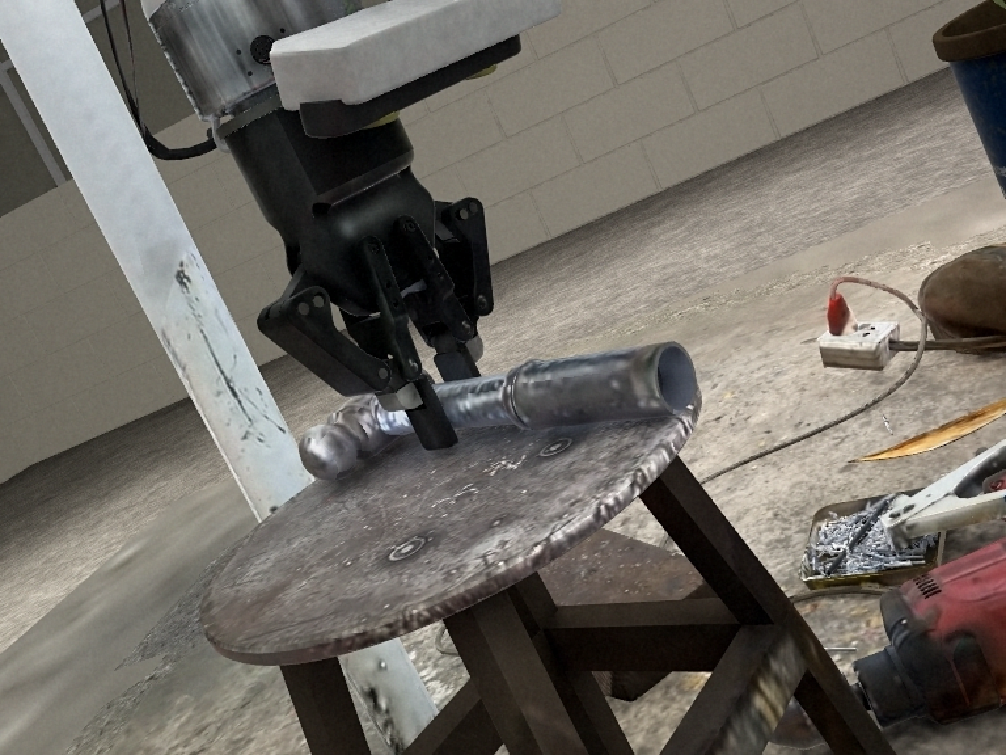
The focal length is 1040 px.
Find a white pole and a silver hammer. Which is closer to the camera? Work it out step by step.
White pole: pixel (64, 63), depth ≈ 61.3 cm
Silver hammer: pixel (533, 395), depth ≈ 44.4 cm
Depths: 44.4 < 61.3
Closer to the camera: silver hammer
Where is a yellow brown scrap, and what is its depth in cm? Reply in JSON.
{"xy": [943, 437], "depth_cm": 89.0}
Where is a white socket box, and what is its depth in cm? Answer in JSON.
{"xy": [844, 328], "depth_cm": 102.7}
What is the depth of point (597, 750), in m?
0.64
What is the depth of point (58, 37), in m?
0.61
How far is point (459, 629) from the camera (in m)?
0.38
